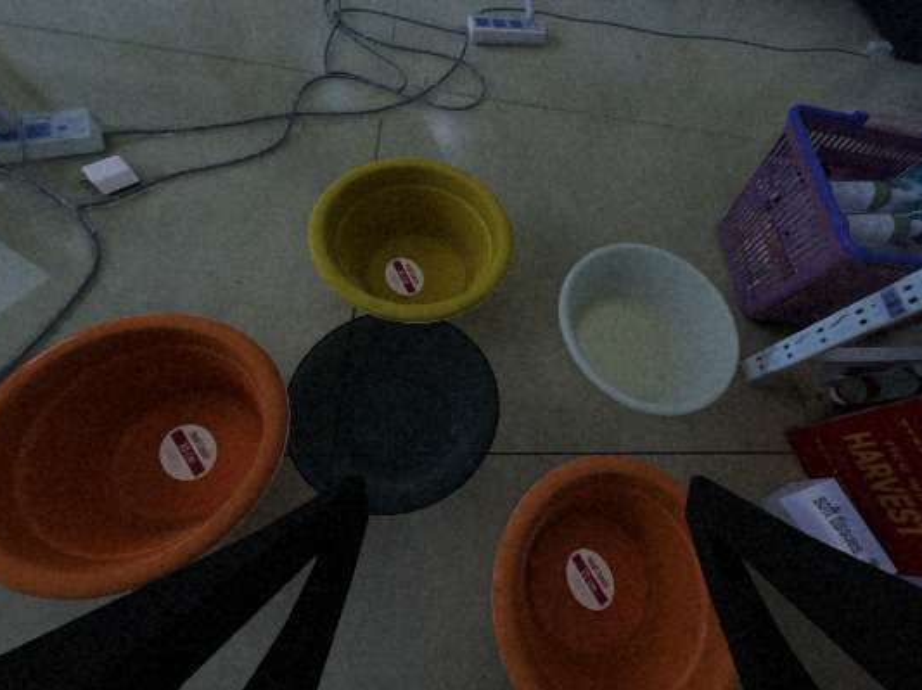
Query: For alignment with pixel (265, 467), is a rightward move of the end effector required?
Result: no
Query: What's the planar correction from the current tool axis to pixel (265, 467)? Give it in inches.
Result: left by 10.9 inches, down by 8.2 inches
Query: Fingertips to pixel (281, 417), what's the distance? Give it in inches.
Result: approximately 17.2 inches
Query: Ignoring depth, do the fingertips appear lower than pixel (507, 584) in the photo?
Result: no
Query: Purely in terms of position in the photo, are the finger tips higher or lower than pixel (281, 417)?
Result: lower
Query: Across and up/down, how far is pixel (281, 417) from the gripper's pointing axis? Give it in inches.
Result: left by 10.8 inches, down by 6.8 inches
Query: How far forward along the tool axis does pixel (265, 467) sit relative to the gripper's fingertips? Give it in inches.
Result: approximately 9.9 inches
